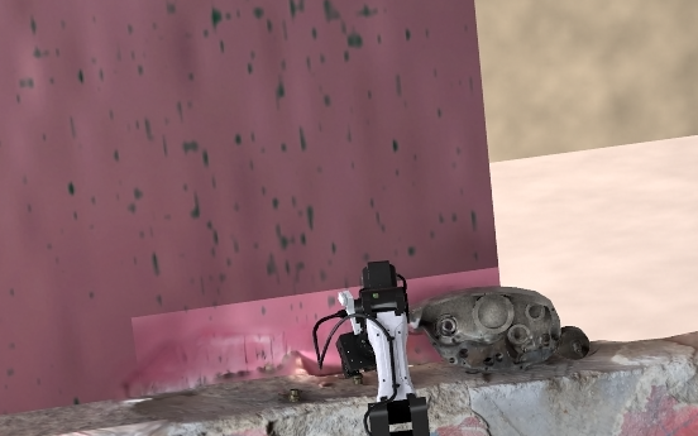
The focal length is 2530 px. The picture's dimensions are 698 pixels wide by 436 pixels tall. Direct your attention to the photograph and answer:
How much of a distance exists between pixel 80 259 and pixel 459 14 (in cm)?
75.8

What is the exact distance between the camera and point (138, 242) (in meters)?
4.250

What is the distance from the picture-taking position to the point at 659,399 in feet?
13.942

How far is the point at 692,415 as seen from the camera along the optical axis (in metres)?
4.263

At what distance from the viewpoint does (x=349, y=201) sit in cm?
428.1

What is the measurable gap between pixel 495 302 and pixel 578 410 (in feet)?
0.757

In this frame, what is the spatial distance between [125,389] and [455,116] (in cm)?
73.0

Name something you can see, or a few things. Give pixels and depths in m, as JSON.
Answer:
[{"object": "crankcase", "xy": [524, 317], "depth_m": 4.296}]

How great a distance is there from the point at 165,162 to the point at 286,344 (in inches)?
15.21

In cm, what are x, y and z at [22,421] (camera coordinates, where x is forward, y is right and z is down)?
(425.4, -55.0, 34.3)

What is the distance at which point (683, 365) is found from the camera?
426.5 cm

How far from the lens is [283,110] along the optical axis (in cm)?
422.6

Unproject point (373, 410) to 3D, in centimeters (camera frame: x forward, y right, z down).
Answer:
(381.5, 3.7, 29.0)

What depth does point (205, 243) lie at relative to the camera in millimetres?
4266

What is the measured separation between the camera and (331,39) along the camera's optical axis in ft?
13.799
